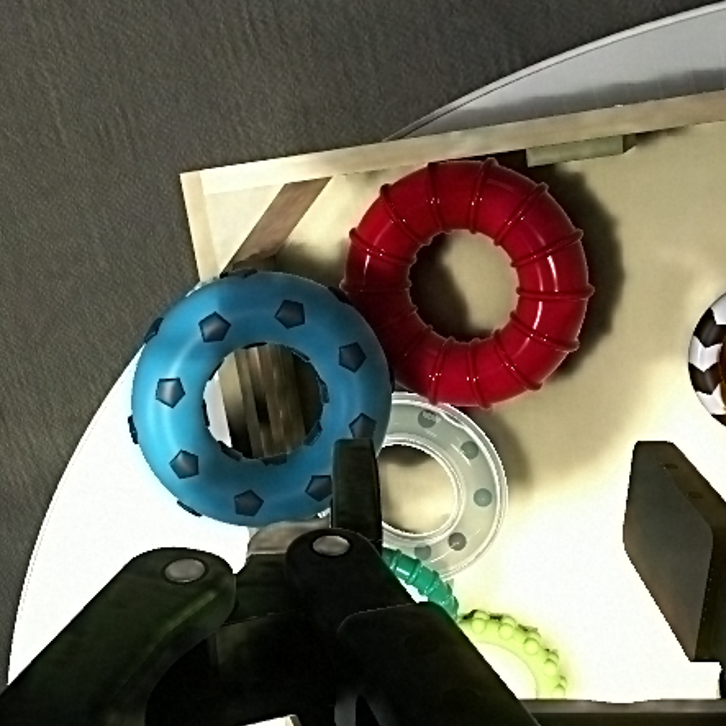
Q: Which one is less deep in the scene, the pale yellow green ring near 530,644 or the blue ring near 186,367? Answer in a sentence.
A: In the depth comparison of the pale yellow green ring near 530,644 and the blue ring near 186,367, the closer one is the blue ring.
Q: Estimate how far from the lens the red ring near 385,263 is. Report lengths in centimeters. Round it. Answer in a sentence.
A: In this image, the depth of the red ring near 385,263 is roughly 36 centimetres.
Q: In three-dimensional space, how far apart are the pale yellow green ring near 530,644 and the red ring near 385,263? Report lengths in centimeters. Round it. Answer in a sentence.
A: The estimated distance from the red ring near 385,263 to the pale yellow green ring near 530,644 is 17 centimetres.
